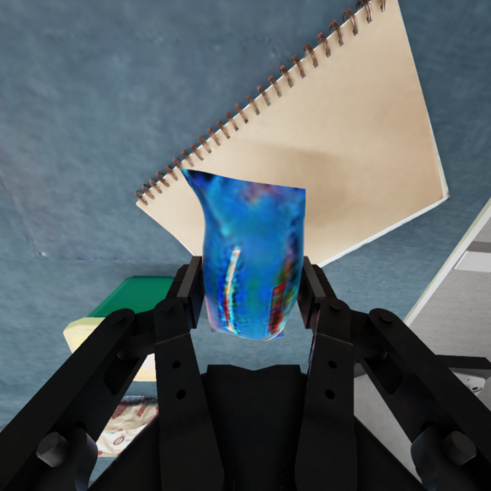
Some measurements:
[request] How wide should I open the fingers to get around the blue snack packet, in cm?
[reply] About 5.3 cm across.
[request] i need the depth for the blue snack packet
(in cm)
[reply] Maybe 10.4 cm.
